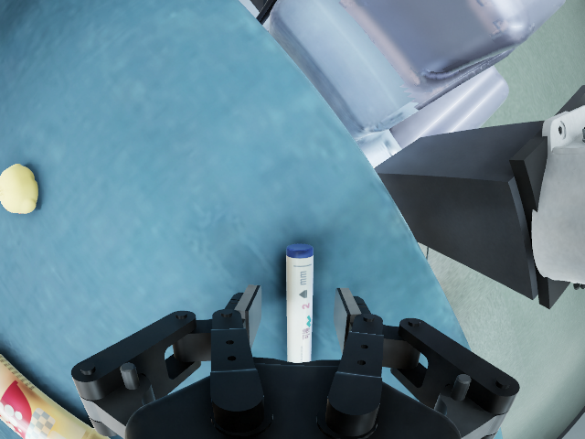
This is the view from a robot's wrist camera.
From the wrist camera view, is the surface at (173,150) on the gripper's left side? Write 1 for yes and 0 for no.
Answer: 1
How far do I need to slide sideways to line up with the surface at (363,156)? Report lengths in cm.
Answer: Right by 3.9 cm
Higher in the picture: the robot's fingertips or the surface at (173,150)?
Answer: The surface at (173,150)
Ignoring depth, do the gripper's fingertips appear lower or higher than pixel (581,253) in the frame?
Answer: Lower
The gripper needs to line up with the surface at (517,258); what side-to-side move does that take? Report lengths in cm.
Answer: Right by 21.5 cm
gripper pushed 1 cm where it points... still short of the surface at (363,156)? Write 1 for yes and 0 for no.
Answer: 1
